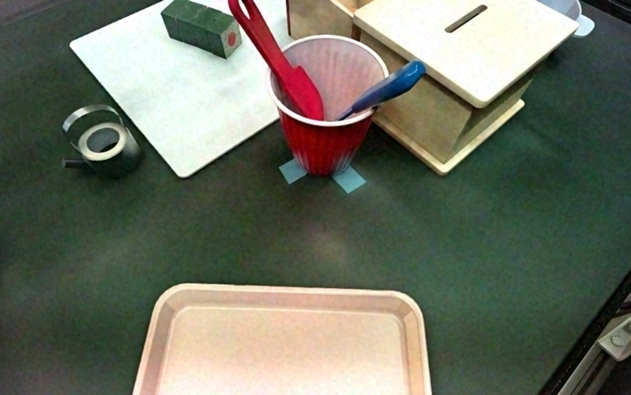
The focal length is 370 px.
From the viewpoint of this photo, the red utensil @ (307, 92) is thirty-four centimetres away.
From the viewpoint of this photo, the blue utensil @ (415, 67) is twenty-three centimetres away.
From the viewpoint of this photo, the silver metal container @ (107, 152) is thirty-five centimetres away.
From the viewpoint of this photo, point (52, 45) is forty-eight centimetres away.
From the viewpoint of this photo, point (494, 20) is thirty-four centimetres away.
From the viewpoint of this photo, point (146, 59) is forty-six centimetres away.
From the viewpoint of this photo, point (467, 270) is thirty-four centimetres away.
